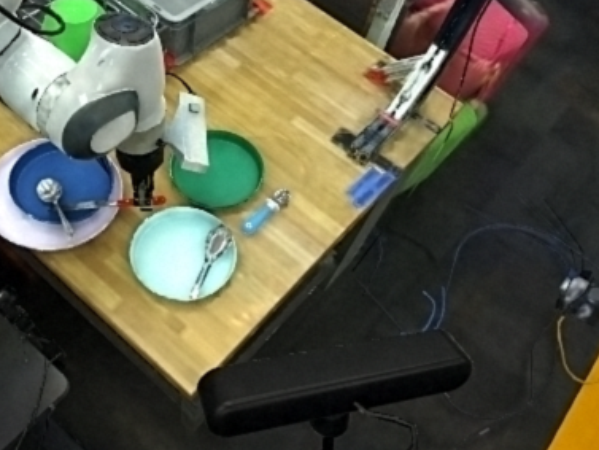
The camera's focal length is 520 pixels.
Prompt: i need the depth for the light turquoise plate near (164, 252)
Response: 894 millimeters

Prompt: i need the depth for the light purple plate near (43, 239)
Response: 856 millimeters

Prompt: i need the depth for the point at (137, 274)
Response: 845 millimeters

